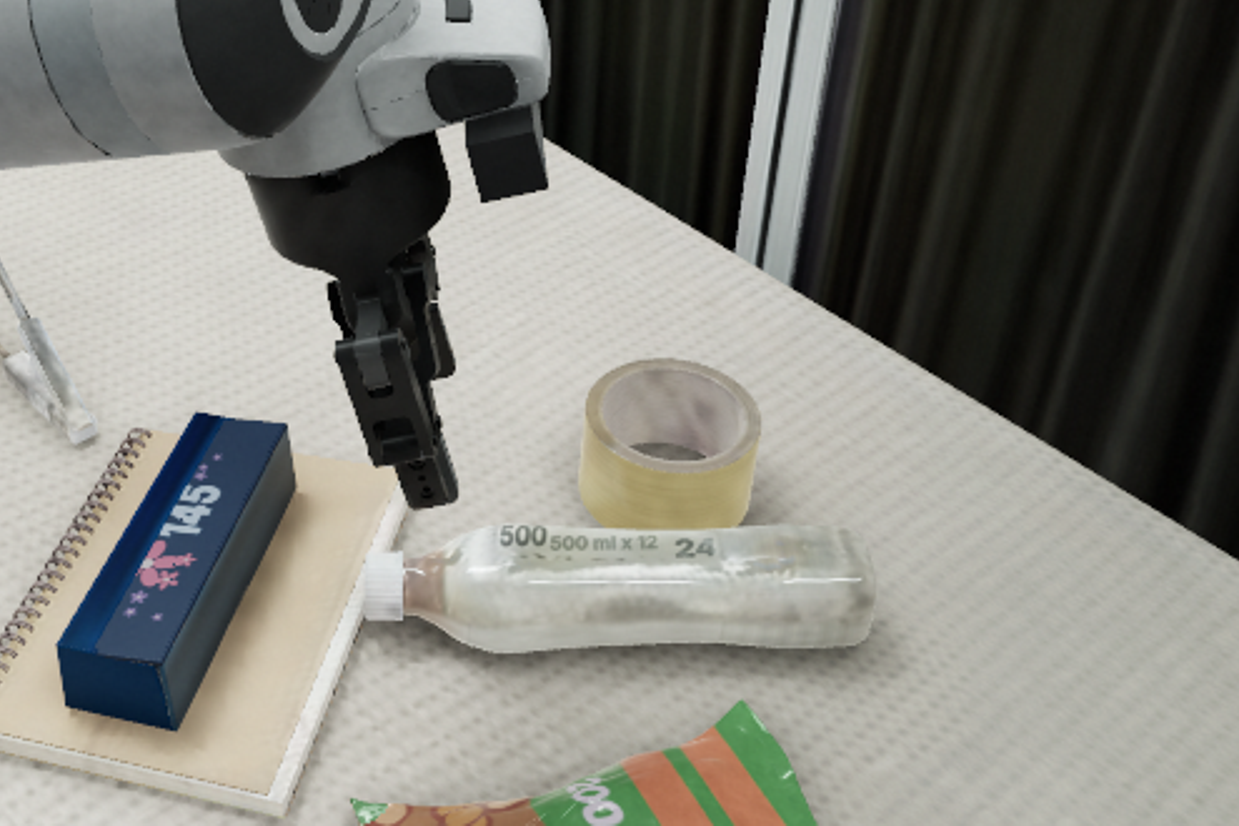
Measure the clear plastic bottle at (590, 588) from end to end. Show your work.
Physical size: about 21.5 cm
Edges: (403, 588), (875, 588)
Size in pixels = 875 - 403 = 472 px
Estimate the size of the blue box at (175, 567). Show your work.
Physical size: about 16.1 cm
Edges: (102, 715), (250, 420)
Size in pixels = sqrt((250 - 102)^2 + (715 - 420)^2) = 330 px
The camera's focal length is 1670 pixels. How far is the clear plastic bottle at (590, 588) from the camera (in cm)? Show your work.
Distance from the camera = focal length * physical size / size in pixels = 1670 * 21.5 / 472 = 76.1 cm
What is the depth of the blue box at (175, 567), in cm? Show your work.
Distance from the camera = focal length * physical size / size in pixels = 1670 * 16.1 / 330 = 81.5 cm
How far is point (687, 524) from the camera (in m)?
0.83
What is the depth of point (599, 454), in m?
0.83
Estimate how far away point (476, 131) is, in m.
0.59
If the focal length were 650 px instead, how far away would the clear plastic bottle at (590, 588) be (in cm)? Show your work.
Distance from the camera = focal length * physical size / size in pixels = 650 * 21.5 / 472 = 29.6 cm
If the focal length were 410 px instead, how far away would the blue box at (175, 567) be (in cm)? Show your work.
Distance from the camera = focal length * physical size / size in pixels = 410 * 16.1 / 330 = 20.0 cm
